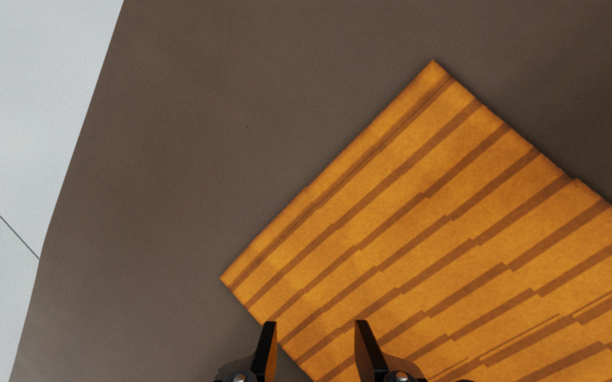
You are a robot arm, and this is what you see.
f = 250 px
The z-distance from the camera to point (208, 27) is 24 cm.
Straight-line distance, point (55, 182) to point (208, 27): 31 cm.
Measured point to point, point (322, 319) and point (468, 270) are 14 cm apart.
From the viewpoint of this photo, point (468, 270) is 20 cm away.
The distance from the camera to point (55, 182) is 35 cm.
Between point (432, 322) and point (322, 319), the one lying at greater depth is point (322, 319).
